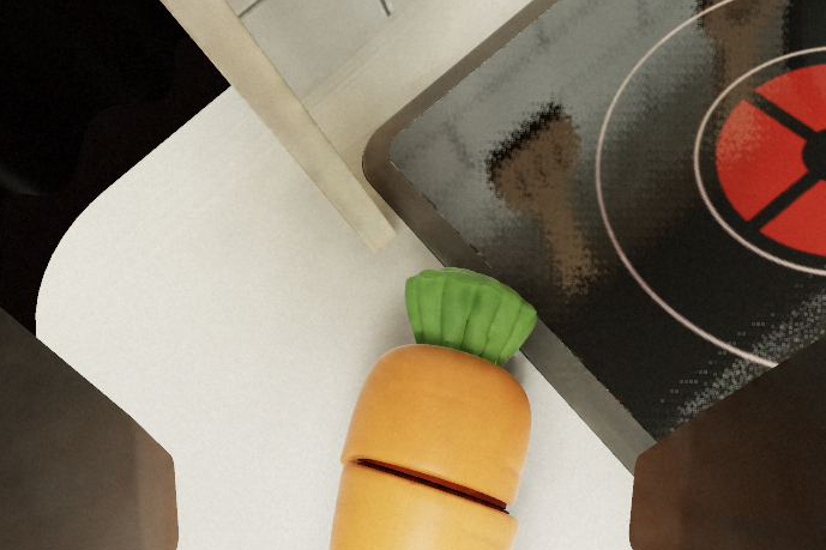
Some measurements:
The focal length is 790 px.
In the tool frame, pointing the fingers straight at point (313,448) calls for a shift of 0.7 in to the left and 1.9 in down.
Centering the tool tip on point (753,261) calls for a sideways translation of 3.2 in to the right.
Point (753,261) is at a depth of 7.0 in.
